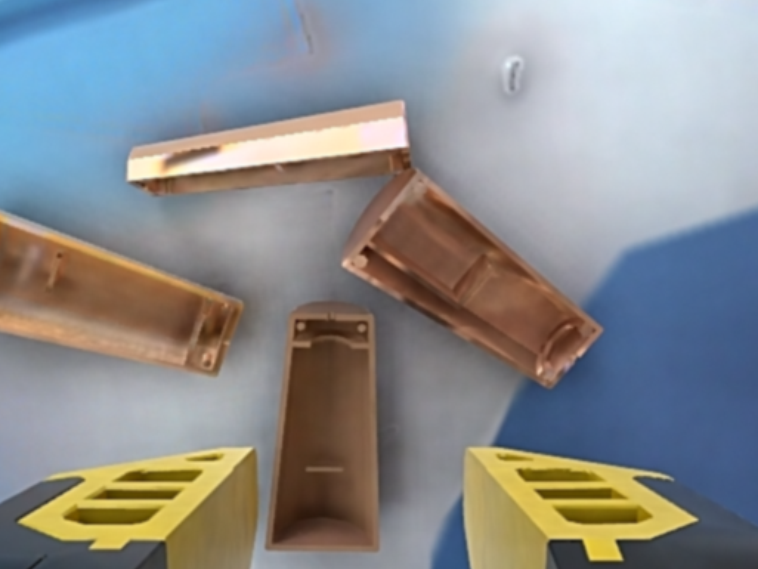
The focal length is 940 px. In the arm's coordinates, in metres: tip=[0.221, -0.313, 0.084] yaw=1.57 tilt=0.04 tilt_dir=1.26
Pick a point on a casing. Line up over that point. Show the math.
Casing: at (318, 515)
Spot straight below the gripper: (357, 423)
Error right in the image ≈ -0.008 m
Error up in the image ≈ -0.021 m
Image right, in the arm's axes = (cos(yaw), sin(yaw)) = (cos(1.57), sin(1.57)) = (0.001, 1.000)
Image up, in the arm's axes = (-sin(yaw), cos(yaw)) = (-1.000, 0.001)
Move = error right × image right + error up × image up = -0.008 × (0.001, 1.000) + (-0.021) × (-1.000, 0.001) = (0.021, -0.008) m
New position = tip + move = (0.221, -0.313) + (0.021, -0.008) = (0.242, -0.321) m
Distance to move = √(0.021² + (-0.008)²) = 0.022 m
Lined up before the move (within 0.02 m)? 0.022 ≥ 0.02, so no
